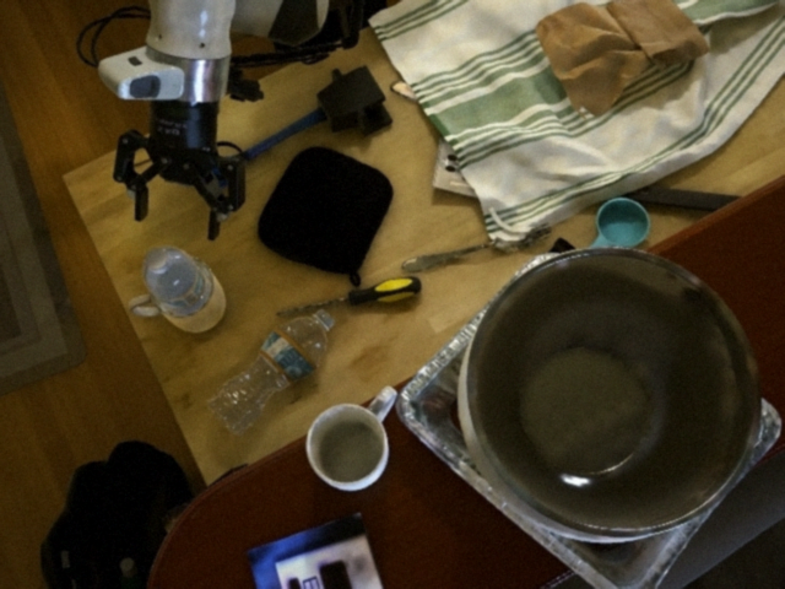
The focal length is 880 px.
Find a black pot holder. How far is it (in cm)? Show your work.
Location: (324, 198)
Endpoints: (304, 263), (347, 155)
Span in pixels = √((347 - 304)² + (263 - 155)²) = 116 px
Actual span ≈ 17.0 cm
Depth = focal length × actual span / span in pixels = 880 × 17.0 / 116 = 129.0 cm
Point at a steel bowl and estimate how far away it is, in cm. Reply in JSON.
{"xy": [557, 382], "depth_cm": 91.2}
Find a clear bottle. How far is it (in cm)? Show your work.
Location: (299, 344)
Endpoints: (222, 422), (328, 315)
Span in pixels = √((328 - 222)² + (422 - 315)²) = 151 px
Actual span ≈ 19.3 cm
Depth = focal length × actual span / span in pixels = 880 × 19.3 / 151 = 112.5 cm
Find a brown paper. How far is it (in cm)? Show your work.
Location: (597, 81)
Endpoints: (555, 75), (676, 5)
Span in pixels = √((676 - 555)² + (75 - 5)²) = 140 px
Actual span ≈ 20.4 cm
Depth = focal length × actual span / span in pixels = 880 × 20.4 / 140 = 128.2 cm
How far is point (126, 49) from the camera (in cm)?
238.8
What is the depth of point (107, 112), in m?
2.336
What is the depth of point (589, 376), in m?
0.913
